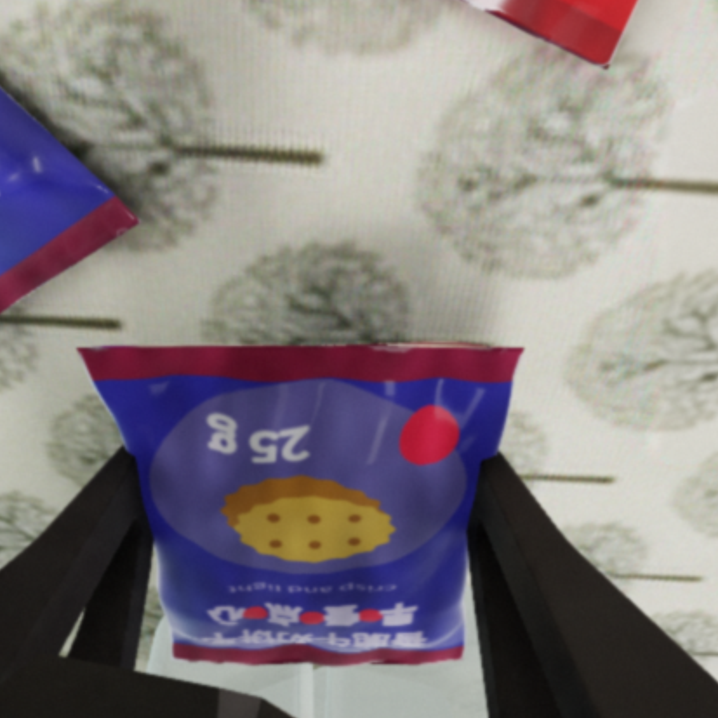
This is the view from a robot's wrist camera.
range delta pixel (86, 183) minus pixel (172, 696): 5 inches
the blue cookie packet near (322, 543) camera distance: 5 inches
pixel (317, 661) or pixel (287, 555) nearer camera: Pixel (287, 555)
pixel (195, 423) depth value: 5 inches
